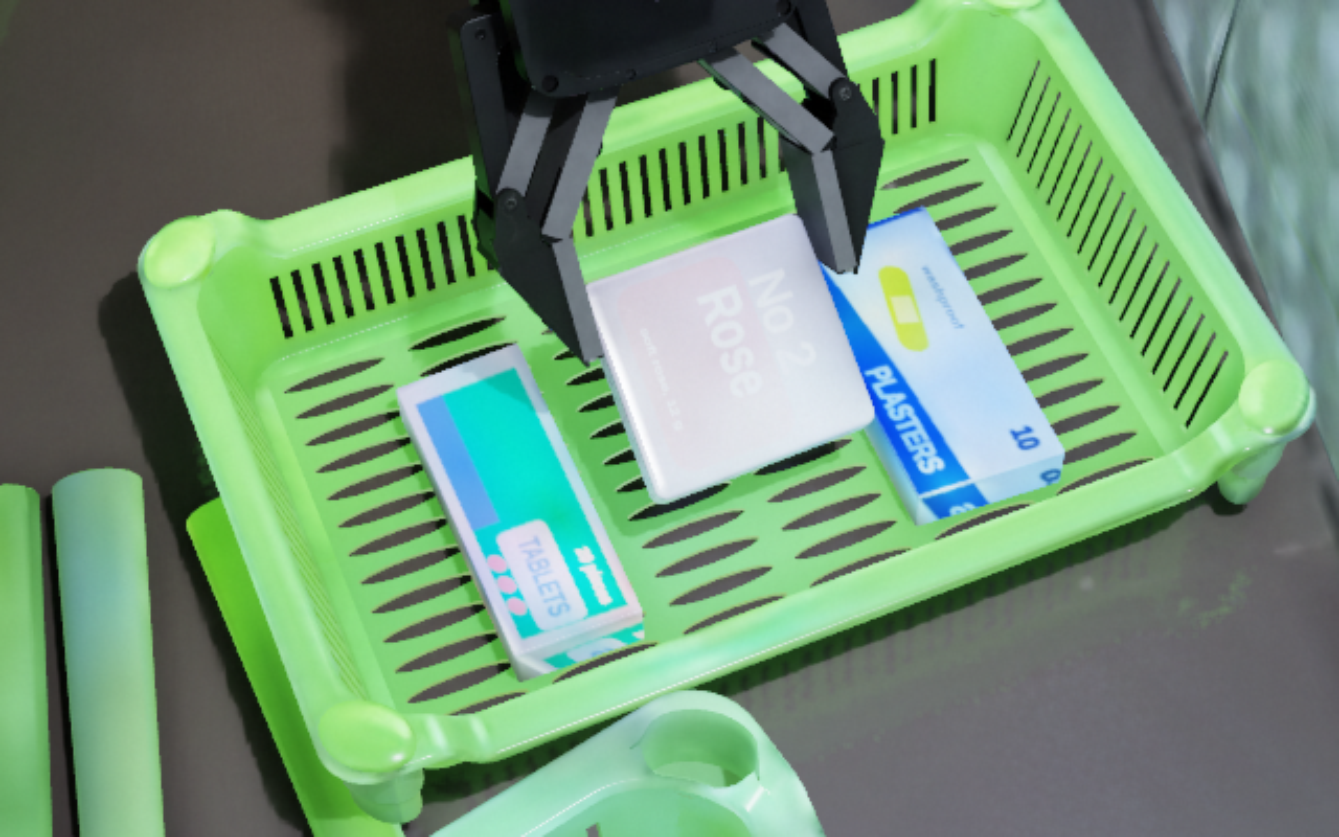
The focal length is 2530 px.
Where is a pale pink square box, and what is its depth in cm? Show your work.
Location: (716, 381)
Edge pixels: (613, 398), (838, 314)
Apparent size = √((838 − 613)² + (398 − 314)²) = 240 px
Actual size ≈ 7.2 cm
Distance = focal length × actual size / apparent size = 2530 × 7.2 / 240 = 75.9 cm
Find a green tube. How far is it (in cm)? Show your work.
Location: (91, 511)
Edge pixels: (65, 656), (152, 651)
Apparent size = √((152 − 65)² + (656 − 651)²) = 87 px
Actual size ≈ 2.5 cm
Distance = focal length × actual size / apparent size = 2530 × 2.5 / 87 = 72.7 cm
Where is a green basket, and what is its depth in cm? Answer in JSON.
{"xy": [233, 383], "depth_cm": 75.8}
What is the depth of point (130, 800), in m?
0.706
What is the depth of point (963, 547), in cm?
71.6
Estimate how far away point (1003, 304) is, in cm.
81.1
